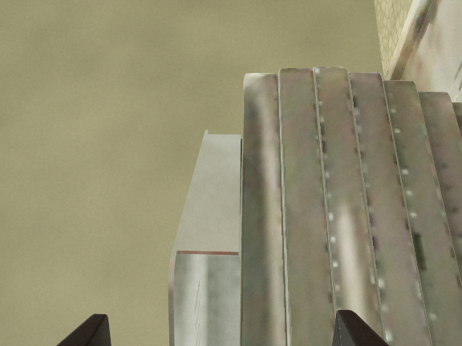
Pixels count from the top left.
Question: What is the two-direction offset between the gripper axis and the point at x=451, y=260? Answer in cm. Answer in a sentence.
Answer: Shift 6.4 cm right and 1.6 cm down.

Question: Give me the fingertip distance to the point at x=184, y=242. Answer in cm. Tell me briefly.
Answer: My estimate: 2.0 cm.

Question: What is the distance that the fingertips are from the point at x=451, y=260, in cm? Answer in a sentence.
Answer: It's 8.3 cm.

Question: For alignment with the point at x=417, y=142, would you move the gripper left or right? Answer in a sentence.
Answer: Pretty sure it's right.

